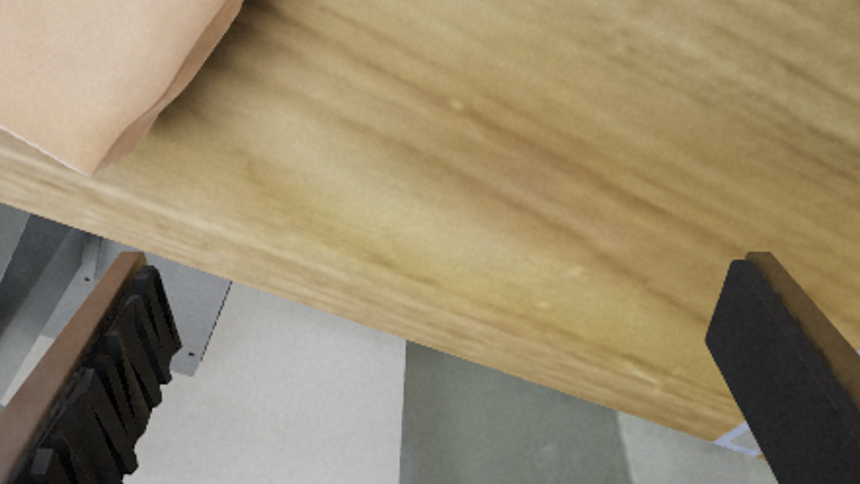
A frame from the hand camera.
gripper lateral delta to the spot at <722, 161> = right by 2.8 inches
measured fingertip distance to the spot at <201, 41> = 2.5 inches
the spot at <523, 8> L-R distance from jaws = right by 0.7 inches
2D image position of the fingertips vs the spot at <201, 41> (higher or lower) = lower
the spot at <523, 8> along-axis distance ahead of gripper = 2.0 inches
